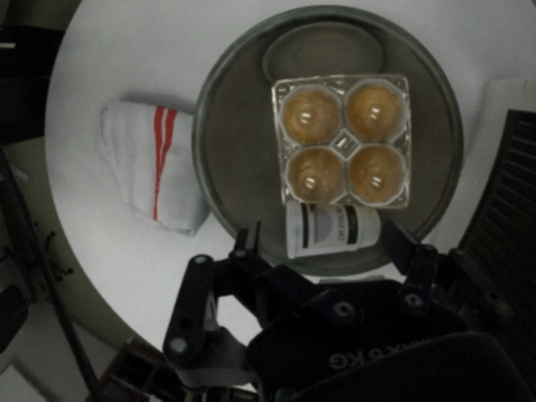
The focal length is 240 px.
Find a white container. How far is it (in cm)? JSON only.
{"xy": [326, 227], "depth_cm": 15.8}
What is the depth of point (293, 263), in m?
0.182
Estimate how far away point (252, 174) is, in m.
0.217
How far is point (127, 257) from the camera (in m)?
0.324
